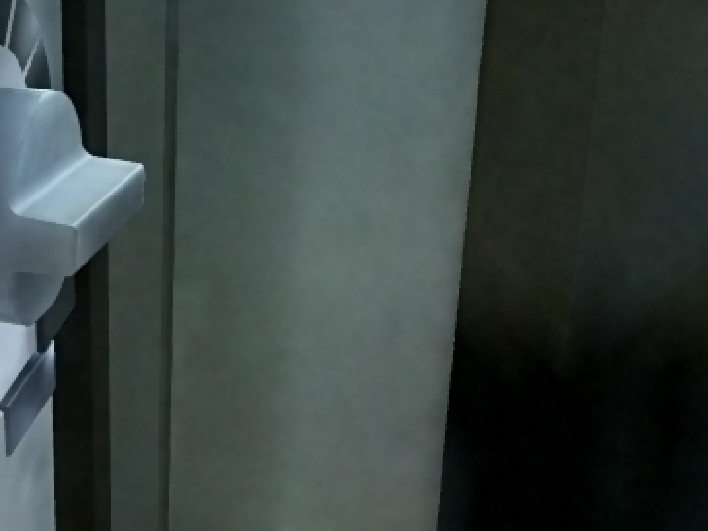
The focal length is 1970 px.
Give the 3D distance separating the spot at (389, 179) and the spot at (286, 399).
Answer: 112 mm
What is the depth value of the spot at (397, 454)?
Answer: 825 mm
What depth would a depth sensor at the camera report for the spot at (45, 403)?
Answer: 384 mm
Quick one: depth of the spot at (259, 177)?
Answer: 775 mm
How far away does the spot at (389, 179) sit from the point where this was shot?
Answer: 767 mm
How far is the spot at (302, 279) from where the picture was taken?
Answer: 793 mm
Could you check if the spot at (259, 14) is closer to the camera than 600 mm?
Answer: no
Please verify whether the lens is less than 1000 mm from the spot at (286, 399).
Answer: yes
